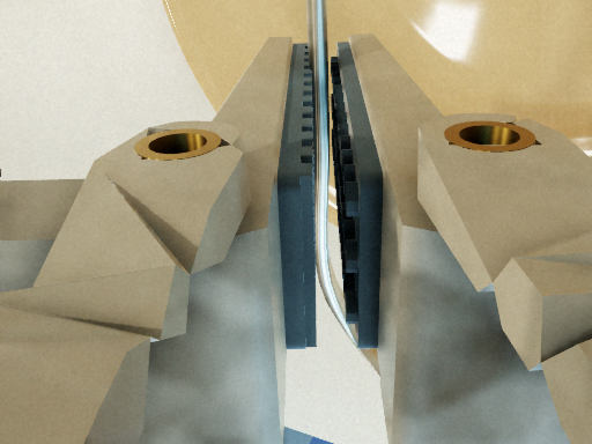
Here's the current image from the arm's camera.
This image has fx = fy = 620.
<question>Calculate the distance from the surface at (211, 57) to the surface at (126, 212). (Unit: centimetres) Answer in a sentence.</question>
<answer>The distance from the surface at (211, 57) to the surface at (126, 212) is 17.4cm.</answer>
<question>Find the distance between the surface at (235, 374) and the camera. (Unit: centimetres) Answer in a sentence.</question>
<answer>Seen from the camera, the surface at (235, 374) lies at a depth of 4.6cm.</answer>
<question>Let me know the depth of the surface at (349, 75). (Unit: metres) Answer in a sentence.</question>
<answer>Measured from the camera, the surface at (349, 75) is 0.080m away.</answer>
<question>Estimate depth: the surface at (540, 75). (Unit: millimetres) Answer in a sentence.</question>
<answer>The estimated depth of the surface at (540, 75) from the camera is 173mm.</answer>
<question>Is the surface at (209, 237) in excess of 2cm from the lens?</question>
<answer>Yes.</answer>
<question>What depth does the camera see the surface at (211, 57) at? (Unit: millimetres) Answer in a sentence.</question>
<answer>Measured from the camera, the surface at (211, 57) is 199mm away.</answer>
